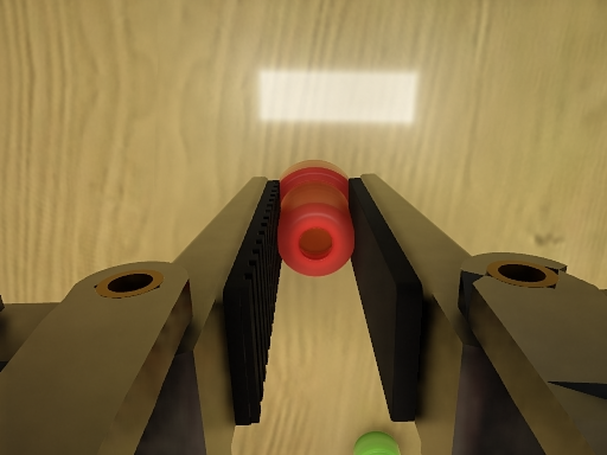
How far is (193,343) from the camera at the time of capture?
38 mm

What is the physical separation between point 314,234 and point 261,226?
34mm

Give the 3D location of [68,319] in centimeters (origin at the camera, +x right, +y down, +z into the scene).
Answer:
(-1.9, 0.7, 3.4)

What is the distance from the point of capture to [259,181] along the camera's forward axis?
103 mm

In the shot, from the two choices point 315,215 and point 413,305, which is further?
point 315,215

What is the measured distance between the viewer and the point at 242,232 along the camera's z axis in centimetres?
6.9

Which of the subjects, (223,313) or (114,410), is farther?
(223,313)

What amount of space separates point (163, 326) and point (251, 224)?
0.139ft

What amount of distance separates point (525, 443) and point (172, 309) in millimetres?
34

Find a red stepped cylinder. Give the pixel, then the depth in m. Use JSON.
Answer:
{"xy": [325, 236], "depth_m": 0.106}

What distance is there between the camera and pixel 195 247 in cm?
6.2

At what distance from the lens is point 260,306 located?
0.202 feet

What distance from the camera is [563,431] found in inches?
0.91

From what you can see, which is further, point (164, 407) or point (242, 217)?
point (242, 217)

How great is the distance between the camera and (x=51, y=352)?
0.097ft

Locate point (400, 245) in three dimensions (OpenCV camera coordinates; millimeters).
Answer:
(14, 3, 63)

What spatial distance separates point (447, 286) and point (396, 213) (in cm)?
2.8

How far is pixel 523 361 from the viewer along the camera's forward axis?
0.028 metres
